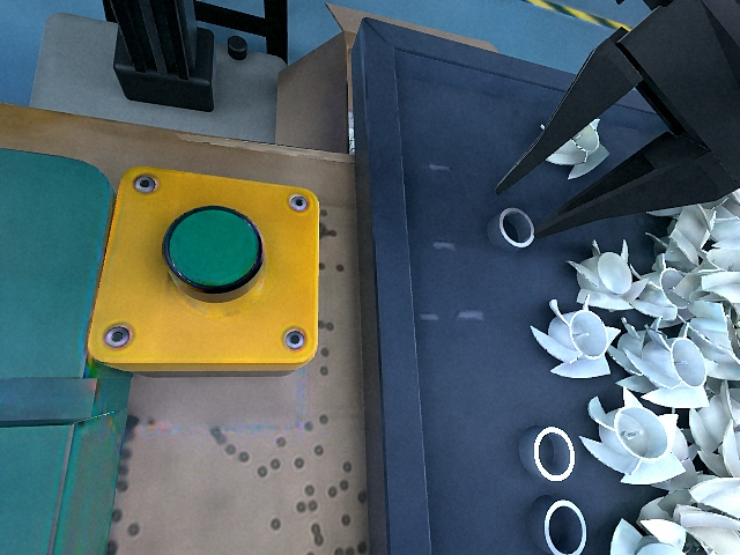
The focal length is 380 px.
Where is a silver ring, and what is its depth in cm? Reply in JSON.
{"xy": [555, 435], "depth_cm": 18.8}
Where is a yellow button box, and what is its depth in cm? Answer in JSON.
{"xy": [183, 313], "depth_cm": 11.9}
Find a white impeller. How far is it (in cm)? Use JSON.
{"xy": [651, 442], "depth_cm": 19.3}
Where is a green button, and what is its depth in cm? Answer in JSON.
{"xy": [202, 251], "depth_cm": 11.4}
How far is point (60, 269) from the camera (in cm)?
11.2
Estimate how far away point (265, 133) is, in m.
0.801
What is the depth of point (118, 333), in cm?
11.2
